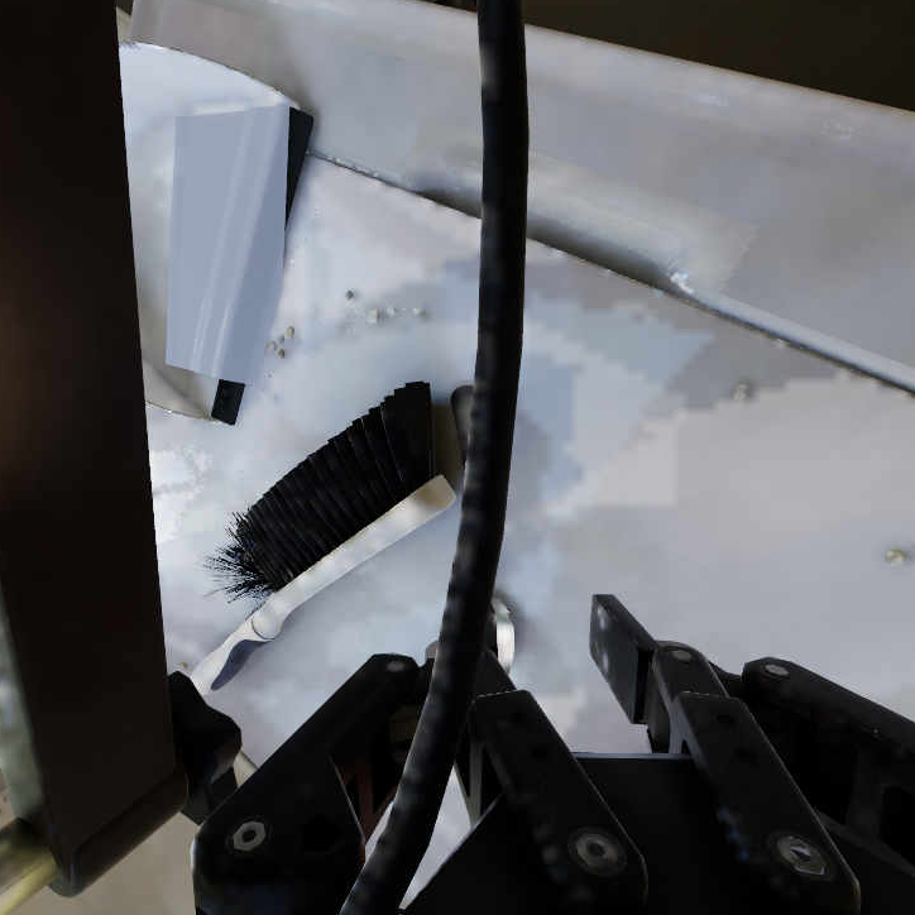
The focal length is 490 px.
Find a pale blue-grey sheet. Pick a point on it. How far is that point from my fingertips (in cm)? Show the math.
Where the fingertips would meet: pixel (538, 621), depth ≈ 16.4 cm
Pale blue-grey sheet: pixel (223, 331), depth ≈ 32.4 cm
Forward = object depth - fingertip depth = 32.4 - 16.4 = 16.0 cm
Right of the fingertips ≈ -17.3 cm
Down from the fingertips ≈ -14.7 cm
Total distance = sqrt(forward^2 + right^2 + down^2) = sqrt(16.0^2 + (-17.3)^2 + (-14.7)^2) = 27.8 cm
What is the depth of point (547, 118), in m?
0.229
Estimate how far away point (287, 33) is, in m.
0.285
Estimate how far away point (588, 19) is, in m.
0.990
